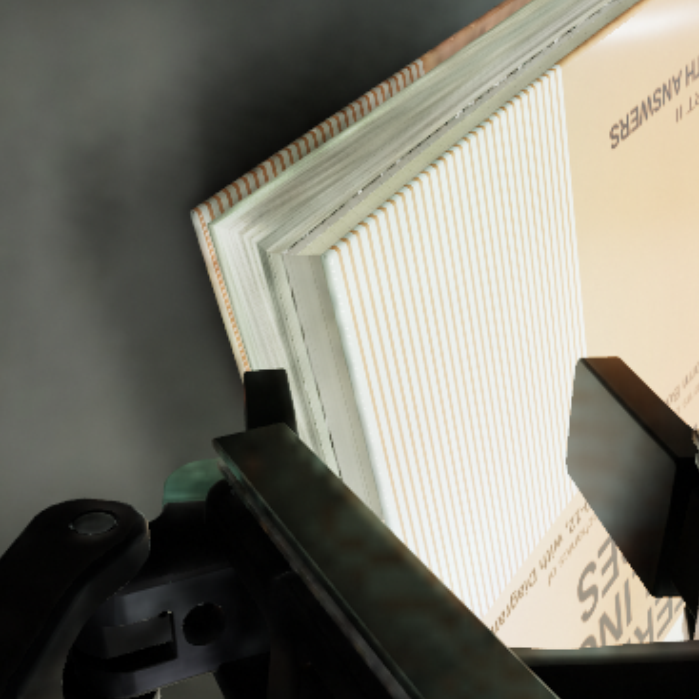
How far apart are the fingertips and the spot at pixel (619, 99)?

About 121mm

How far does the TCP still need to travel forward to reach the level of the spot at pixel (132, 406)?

About 37mm

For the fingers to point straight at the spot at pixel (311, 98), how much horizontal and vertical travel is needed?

Left by 13mm, up by 43mm

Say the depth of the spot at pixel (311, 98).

About 225mm

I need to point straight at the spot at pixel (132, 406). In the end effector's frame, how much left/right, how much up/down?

Left by 53mm, down by 15mm

